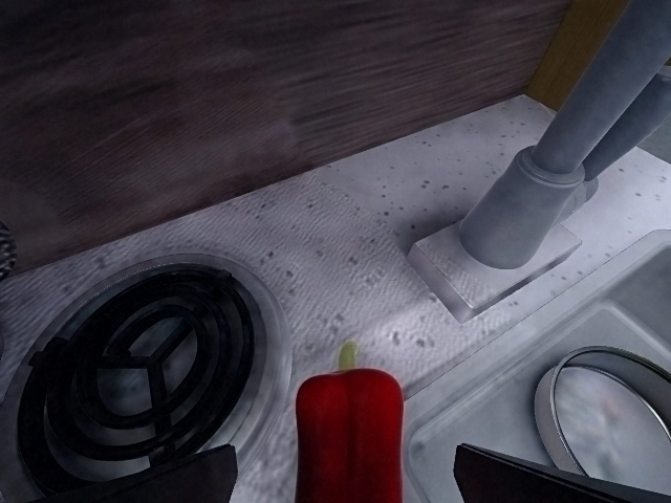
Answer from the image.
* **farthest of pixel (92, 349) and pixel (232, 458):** pixel (92, 349)
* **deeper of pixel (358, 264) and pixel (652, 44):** pixel (358, 264)
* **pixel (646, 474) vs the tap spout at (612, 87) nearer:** the tap spout at (612, 87)
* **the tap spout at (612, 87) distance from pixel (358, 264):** 13.5 centimetres
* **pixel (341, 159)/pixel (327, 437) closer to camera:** pixel (327, 437)
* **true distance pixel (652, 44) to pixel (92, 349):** 24.2 centimetres
